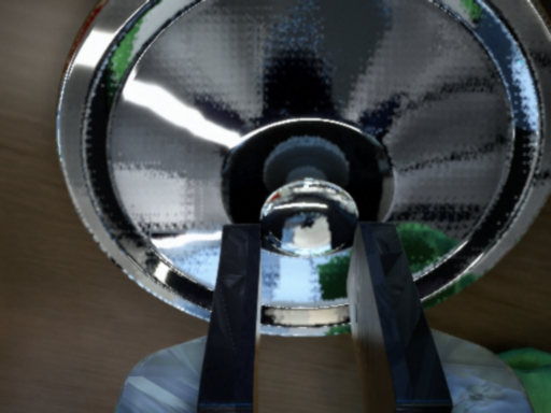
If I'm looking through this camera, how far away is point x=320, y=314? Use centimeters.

The depth is 11.4 centimeters.

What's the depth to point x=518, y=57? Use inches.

It's 2.7 inches away.

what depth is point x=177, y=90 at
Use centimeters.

That's 7.5 centimeters.

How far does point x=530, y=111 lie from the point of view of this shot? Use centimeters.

Its depth is about 7.5 centimeters.

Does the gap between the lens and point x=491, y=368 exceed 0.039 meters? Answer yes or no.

yes

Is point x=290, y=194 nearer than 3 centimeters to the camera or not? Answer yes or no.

no

